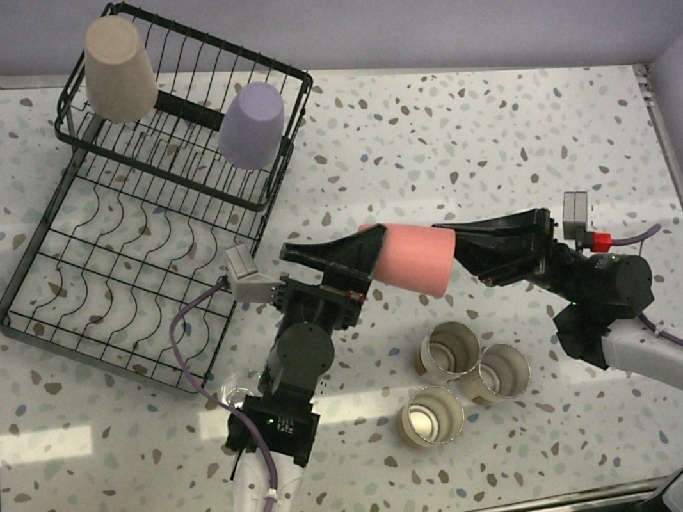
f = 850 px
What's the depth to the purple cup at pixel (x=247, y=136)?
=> Roughly 0.992 metres from the viewpoint.
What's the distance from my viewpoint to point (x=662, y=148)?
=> It's 1.511 metres away.
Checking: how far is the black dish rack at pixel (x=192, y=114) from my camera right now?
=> It's about 1.254 metres away.
